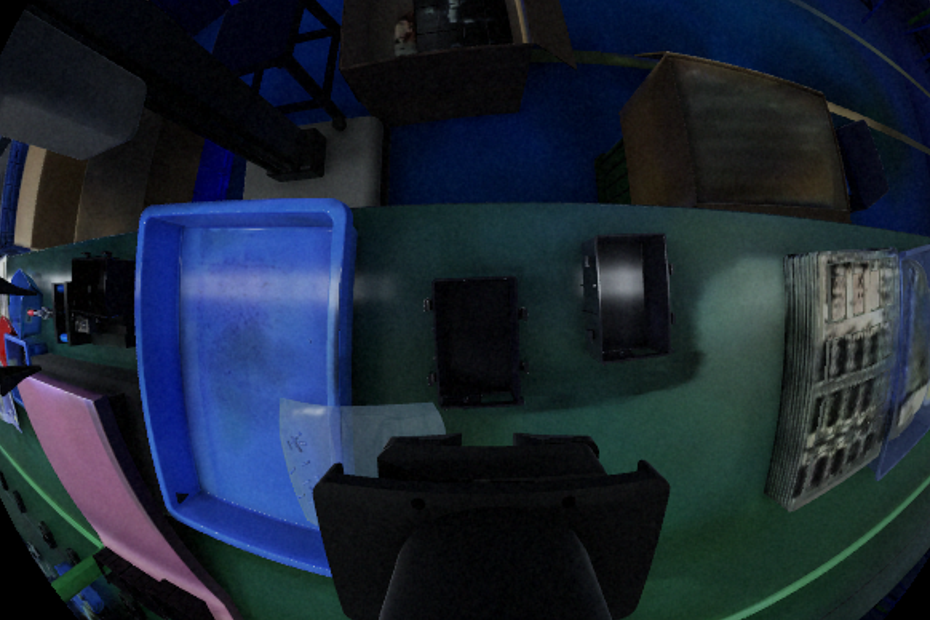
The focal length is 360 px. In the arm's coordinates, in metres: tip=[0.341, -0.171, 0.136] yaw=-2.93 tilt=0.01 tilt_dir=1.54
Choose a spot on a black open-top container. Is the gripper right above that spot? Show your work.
Black open-top container: pixel (483, 306)
Spot straight below the gripper: (484, 363)
Gap right in the picture ≈ -0.001 m
Gap up in the picture ≈ 0.063 m
Picture right, in the arm's axes = (cos(yaw), sin(yaw)) = (cos(-2.93), sin(-2.93)) = (-0.978, -0.210)
Picture up, in the arm's axes = (-sin(yaw), cos(yaw)) = (0.210, -0.978)
Move = gap right · picture right + gap up · picture up = -0.001 · (-0.978, -0.210) + 0.063 · (0.210, -0.978) = (0.014, -0.061) m
Goal = tip + move = (0.341, -0.171) + (0.014, -0.061) = (0.355, -0.232) m
Distance to move = √(0.014² + (-0.061)²) = 0.063 m
Lined up (within 0.02 m)? 0.063 ≥ 0.02, so no
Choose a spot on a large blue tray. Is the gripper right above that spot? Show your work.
Large blue tray: pixel (210, 389)
Spot straight below the gripper: (484, 363)
Gap right in the picture ≈ -0.367 m
Gap up in the picture ≈ -0.056 m
Picture right, in the arm's axes = (cos(yaw), sin(yaw)) = (cos(-2.93), sin(-2.93)) = (-0.978, -0.210)
Picture up, in the arm's axes = (-sin(yaw), cos(yaw)) = (0.210, -0.978)
Move = gap right · picture right + gap up · picture up = -0.367 · (-0.978, -0.210) + (-0.056) · (0.210, -0.978) = (0.347, 0.132) m
Goal = tip + move = (0.341, -0.171) + (0.347, 0.132) = (0.688, -0.039) m
Distance to move = √(0.347² + 0.132²) = 0.371 m
Lined up (within 0.02 m)? 0.371 ≥ 0.02, so no
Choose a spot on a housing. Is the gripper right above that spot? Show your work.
Housing: pixel (612, 283)
Spot straight below the gripper: (484, 363)
Gap right in the picture ≈ 0.142 m
Gap up in the picture ≈ 0.085 m
Picture right, in the arm's axes = (cos(yaw), sin(yaw)) = (cos(-2.93), sin(-2.93)) = (-0.978, -0.210)
Picture up, in the arm's axes = (-sin(yaw), cos(yaw)) = (0.210, -0.978)
Move = gap right · picture right + gap up · picture up = 0.142 · (-0.978, -0.210) + 0.085 · (0.210, -0.978) = (-0.121, -0.113) m
Goal = tip + move = (0.341, -0.171) + (-0.121, -0.113) = (0.220, -0.284) m
Distance to move = √((-0.121)² + (-0.113)²) = 0.166 m
Lined up (within 0.02 m)? 0.166 ≥ 0.02, so no
